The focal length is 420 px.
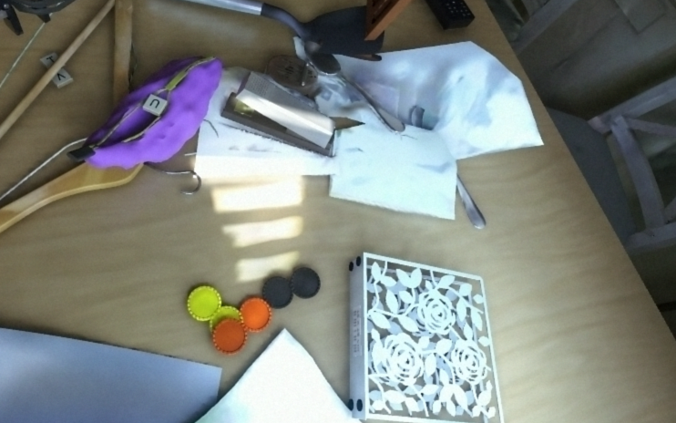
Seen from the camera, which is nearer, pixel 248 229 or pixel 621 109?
pixel 248 229

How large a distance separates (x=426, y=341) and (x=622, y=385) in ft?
0.918

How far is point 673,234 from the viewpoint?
1002 mm

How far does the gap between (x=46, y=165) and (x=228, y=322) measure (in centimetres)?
25.2

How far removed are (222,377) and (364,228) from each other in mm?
228

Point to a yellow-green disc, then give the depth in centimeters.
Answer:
(199, 303), 40.6 centimeters

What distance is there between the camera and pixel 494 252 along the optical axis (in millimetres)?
568

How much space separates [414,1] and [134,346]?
67.8 cm

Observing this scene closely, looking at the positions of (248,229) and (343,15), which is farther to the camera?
(343,15)

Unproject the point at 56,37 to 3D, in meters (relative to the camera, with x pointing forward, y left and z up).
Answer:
(0.456, 0.343, 0.211)

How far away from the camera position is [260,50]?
1.834ft

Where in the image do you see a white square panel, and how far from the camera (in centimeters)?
(359,311), 43.9 centimeters

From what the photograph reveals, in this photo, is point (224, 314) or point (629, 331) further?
point (629, 331)

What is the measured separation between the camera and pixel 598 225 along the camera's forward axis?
0.654 meters

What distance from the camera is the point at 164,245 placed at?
0.418m

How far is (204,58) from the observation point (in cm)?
47.3

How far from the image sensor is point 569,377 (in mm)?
536

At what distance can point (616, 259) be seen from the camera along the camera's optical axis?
639mm

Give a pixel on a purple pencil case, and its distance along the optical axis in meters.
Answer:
[143, 140], 0.398 meters

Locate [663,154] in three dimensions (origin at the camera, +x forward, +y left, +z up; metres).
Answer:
(1.260, -0.885, 0.162)
